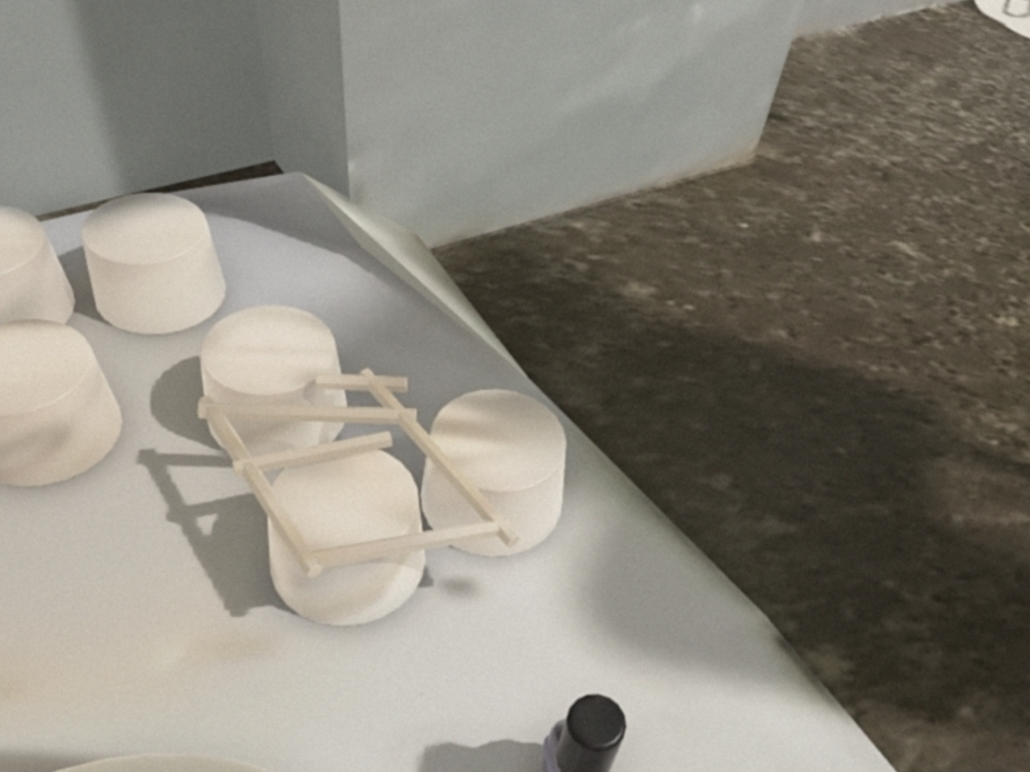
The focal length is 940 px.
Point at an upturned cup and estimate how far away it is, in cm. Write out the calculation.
Position in the image: (129, 261)
Edge pixels: (139, 193), (168, 331)
Span in the image = sqrt((168 - 139)^2 + (331 - 193)^2) = 141 px
Physical span: about 5.9 cm
Depth = focal length * physical span / span in the image = 940 * 5.9 / 141 = 39.3 cm
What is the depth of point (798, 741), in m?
0.298
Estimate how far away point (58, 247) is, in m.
0.410
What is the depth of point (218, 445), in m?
0.349
